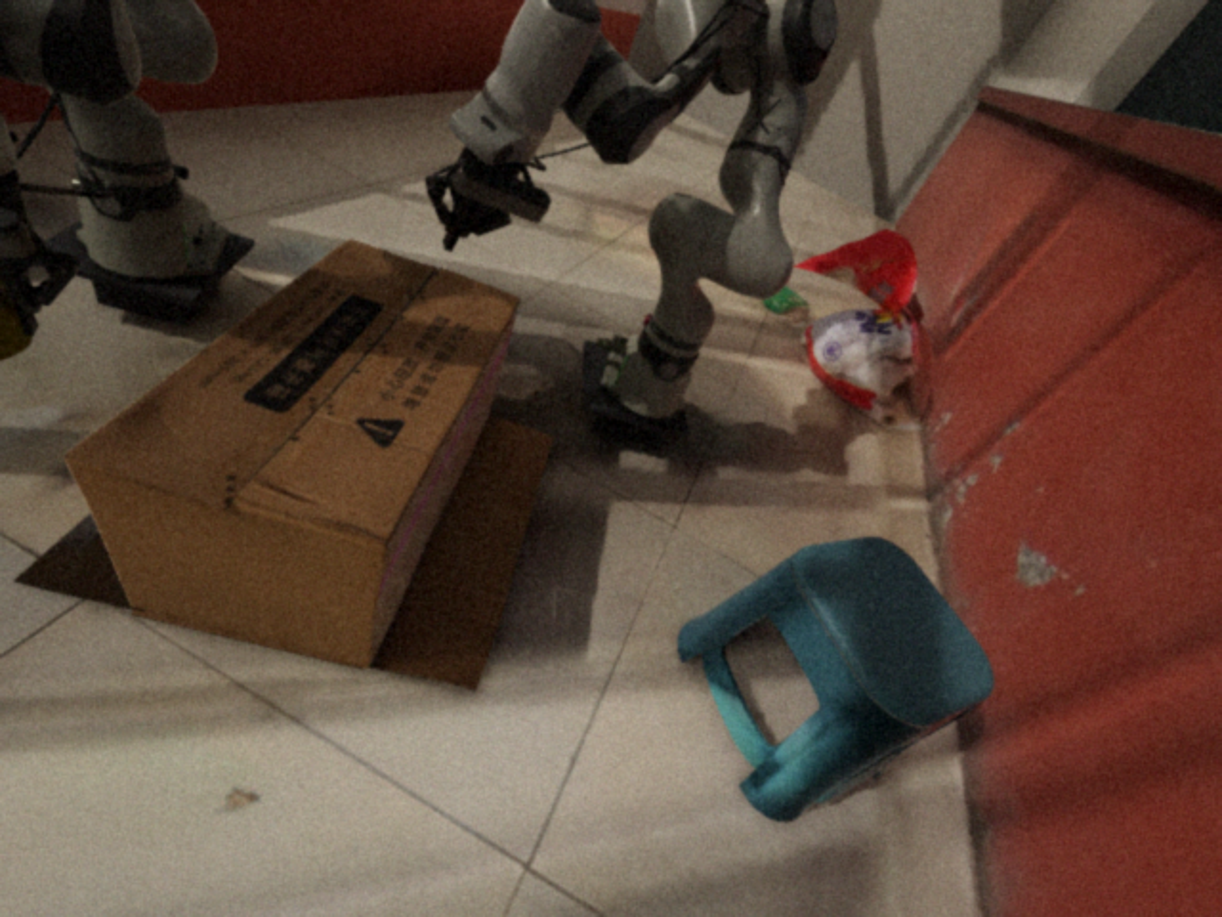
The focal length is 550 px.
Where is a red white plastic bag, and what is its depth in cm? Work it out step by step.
Pixel: (886, 384)
Endpoints: (847, 244), (880, 423)
Apparent size = √((880 − 847)² + (423 − 244)²) = 182 px
Actual size ≈ 57.9 cm
Depth = focal length × actual size ÷ apparent size = 550 × 57.9 ÷ 182 = 175.0 cm
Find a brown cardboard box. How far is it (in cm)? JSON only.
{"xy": [304, 486], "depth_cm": 53.7}
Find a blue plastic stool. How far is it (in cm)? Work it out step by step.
Pixel: (894, 619)
Endpoints: (730, 733), (942, 596)
Apparent size = √((942 − 730)² + (733 − 596)²) = 252 px
Actual size ≈ 35.4 cm
Depth = focal length × actual size ÷ apparent size = 550 × 35.4 ÷ 252 = 77.3 cm
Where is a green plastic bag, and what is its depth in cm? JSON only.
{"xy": [797, 304], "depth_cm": 199.2}
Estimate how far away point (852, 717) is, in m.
0.648
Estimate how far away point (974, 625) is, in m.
1.085
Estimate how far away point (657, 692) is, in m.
0.826
